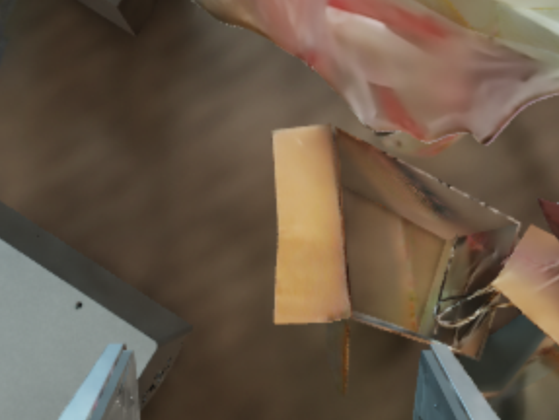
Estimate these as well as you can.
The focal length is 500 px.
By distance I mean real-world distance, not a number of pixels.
need distance the point at (53, 370) to the point at (513, 187)
Use a full sentence.
Answer: A string stretched from the point at (53, 370) to the point at (513, 187) would measure 99.3 cm.
need distance the point at (380, 203) to the point at (186, 59)
Use a full sentence.
Answer: A string stretched from the point at (380, 203) to the point at (186, 59) would measure 58.0 cm.
need distance the point at (374, 183) to the point at (332, 94)
Use a full sentence.
Answer: A string stretched from the point at (374, 183) to the point at (332, 94) would measure 30.0 cm.
Is the point at (380, 203) nearer the camera than the point at (400, 189), or is it the reverse? Use a full sentence.
Answer: When the point at (380, 203) and the point at (400, 189) are compared by distance to the camera, the closer is the point at (400, 189).
Can you tell if the point at (374, 183) is closer to the camera than the point at (53, 370)? Yes or no?
Answer: No.
